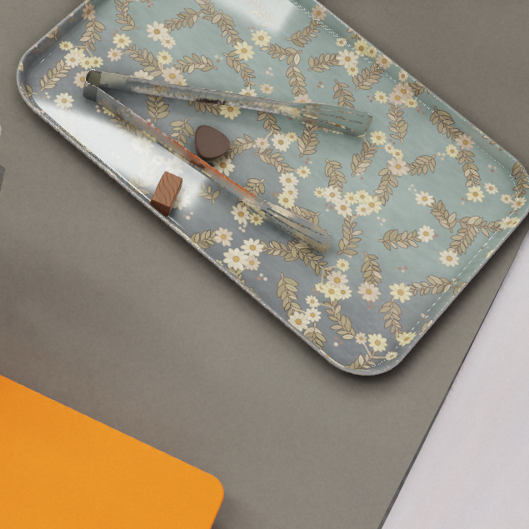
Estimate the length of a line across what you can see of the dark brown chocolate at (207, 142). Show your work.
True size: about 3.3 cm
Edge pixels: (194, 133), (223, 154)
Apparent size = sqrt((223 - 194)^2 + (154 - 133)^2) = 36 px
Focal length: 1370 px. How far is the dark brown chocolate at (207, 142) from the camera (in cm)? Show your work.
Depth = focal length * true size / apparent size = 1370 * 3.3 / 36 = 125.6 cm
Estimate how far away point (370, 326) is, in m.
1.226
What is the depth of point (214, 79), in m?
1.305
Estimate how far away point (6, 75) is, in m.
1.286
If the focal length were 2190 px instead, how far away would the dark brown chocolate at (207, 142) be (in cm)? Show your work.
Depth = focal length * true size / apparent size = 2190 * 3.3 / 36 = 200.8 cm
